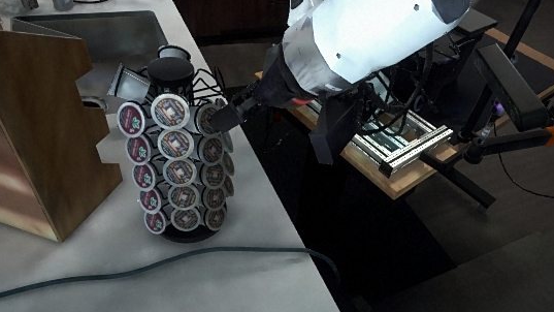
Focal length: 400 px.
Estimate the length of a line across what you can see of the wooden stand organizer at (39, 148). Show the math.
Physical size ~ 35.5 cm
Edge pixels: (27, 22), (27, 231)
Size in pixels = 231 - 22 = 209 px
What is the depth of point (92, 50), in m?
1.40
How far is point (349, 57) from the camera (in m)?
0.38
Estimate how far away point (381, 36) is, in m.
0.34
